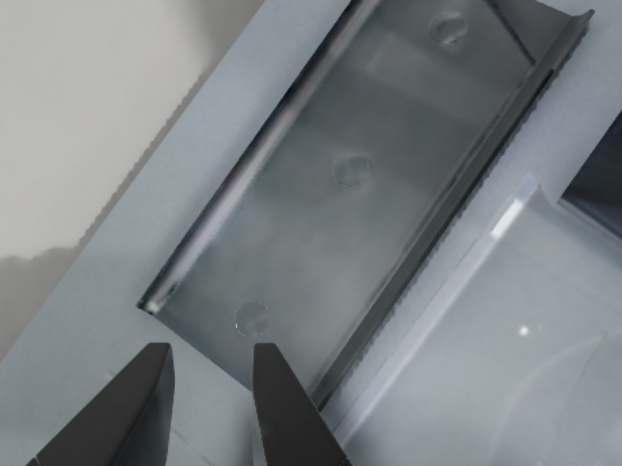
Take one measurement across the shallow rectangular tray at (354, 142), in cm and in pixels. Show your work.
Physical span ≈ 6.8 cm
Edge pixels: (279, 102), (451, 220)
Span in the image = √((451 - 279)² + (220 - 102)²) = 209 px
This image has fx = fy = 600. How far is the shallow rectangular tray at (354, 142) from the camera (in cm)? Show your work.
Distance from the camera = focal length · physical span / span in the image = 600 · 6.8 / 209 = 19.5 cm
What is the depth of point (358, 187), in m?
0.193
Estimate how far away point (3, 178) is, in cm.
17.5
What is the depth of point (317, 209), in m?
0.194
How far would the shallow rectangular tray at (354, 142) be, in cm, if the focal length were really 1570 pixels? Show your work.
Distance from the camera = focal length · physical span / span in the image = 1570 · 6.8 / 209 = 51.1 cm
